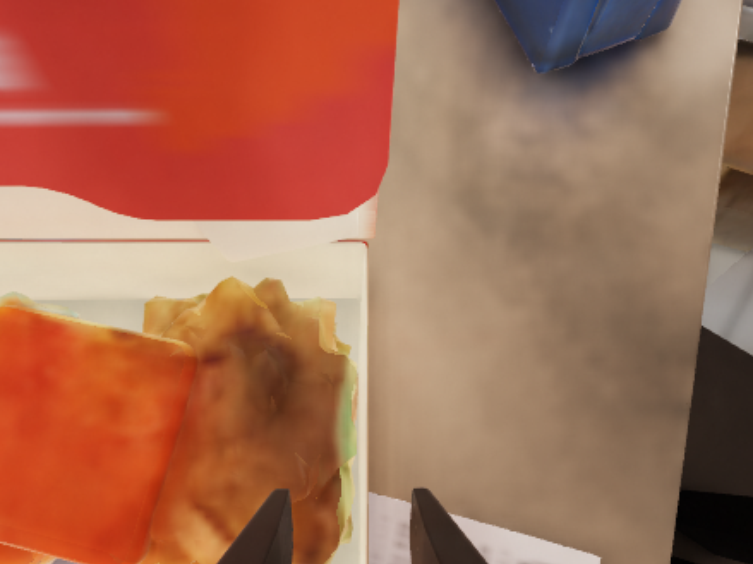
I need the approach-axis distance from the fingertips to the food at column 64, row 417.
Answer:
40mm
I need the approach-axis distance from the fingertips to the point at column 438, row 14.
Answer:
183mm
I need the approach-axis distance from the fingertips to the point at column 429, row 222.
Answer:
123mm
I need the approach-axis distance from the fingertips to the point at column 491, row 355.
Answer:
90mm
Which way and how far, horizontally and vertically, to line the fingers up with the point at column 438, row 14?
Answer:
right 37mm, up 95mm
Do we move right or left to line up with the point at column 429, row 222?
Answer:
right
How far left or right of the fingertips is the food at column 64, row 417?
Answer:
left 78mm
